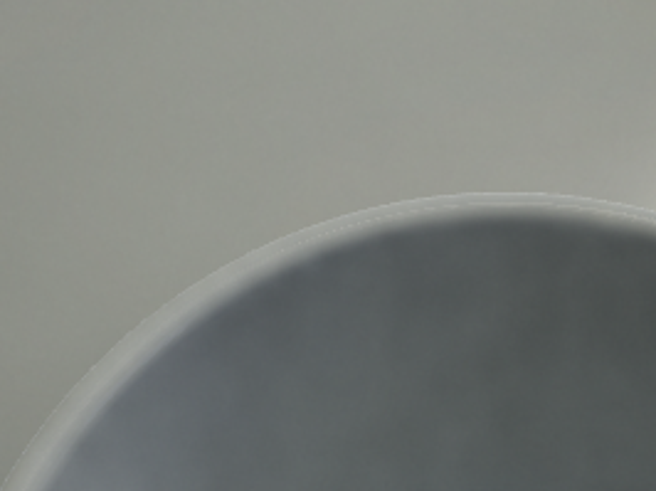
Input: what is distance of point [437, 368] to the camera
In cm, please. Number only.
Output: 10.7
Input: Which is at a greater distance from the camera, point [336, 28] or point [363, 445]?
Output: point [336, 28]
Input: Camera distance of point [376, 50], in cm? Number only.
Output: 27.2
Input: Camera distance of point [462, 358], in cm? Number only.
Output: 10.6
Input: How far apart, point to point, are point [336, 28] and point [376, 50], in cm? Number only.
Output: 1.3
